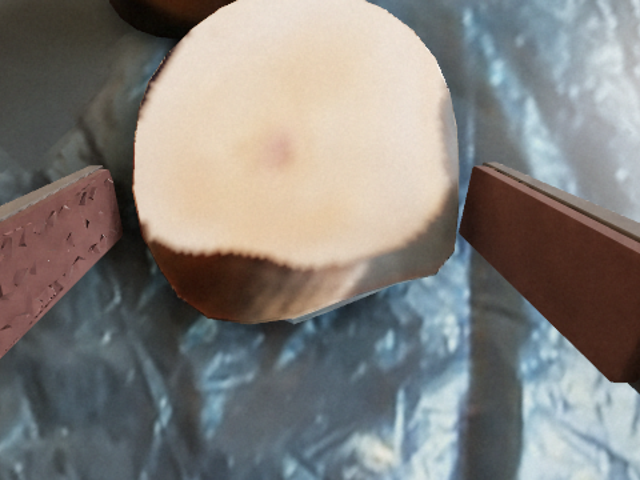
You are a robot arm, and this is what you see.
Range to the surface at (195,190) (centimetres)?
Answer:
Depth: 8.8 centimetres.
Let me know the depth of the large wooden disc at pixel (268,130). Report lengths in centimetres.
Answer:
I'd say 9.2 centimetres.
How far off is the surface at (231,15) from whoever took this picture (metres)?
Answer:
It's 0.097 metres away.
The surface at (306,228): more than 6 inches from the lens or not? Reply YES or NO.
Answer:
NO
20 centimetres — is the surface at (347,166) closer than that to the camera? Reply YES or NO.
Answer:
YES
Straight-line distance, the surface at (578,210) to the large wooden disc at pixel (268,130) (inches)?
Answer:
approx 2.7 inches
